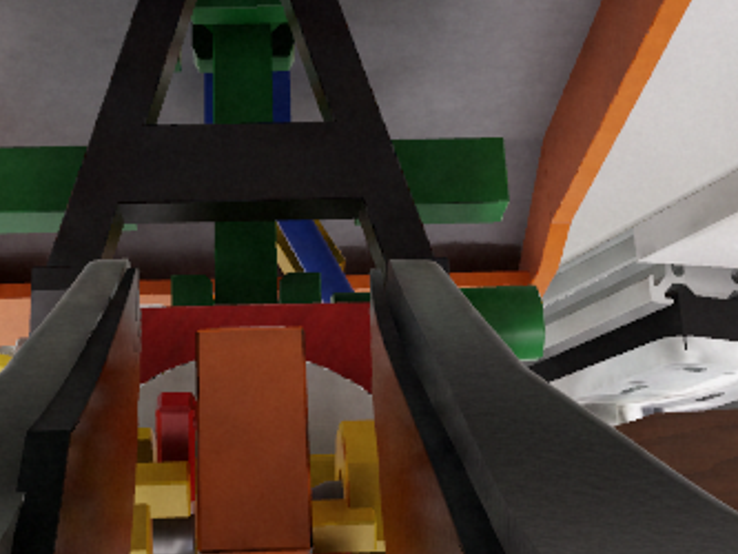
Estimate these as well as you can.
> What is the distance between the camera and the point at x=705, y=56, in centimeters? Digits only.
40
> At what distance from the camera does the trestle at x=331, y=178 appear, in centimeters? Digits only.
24
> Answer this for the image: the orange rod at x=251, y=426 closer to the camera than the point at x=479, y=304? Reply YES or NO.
YES.
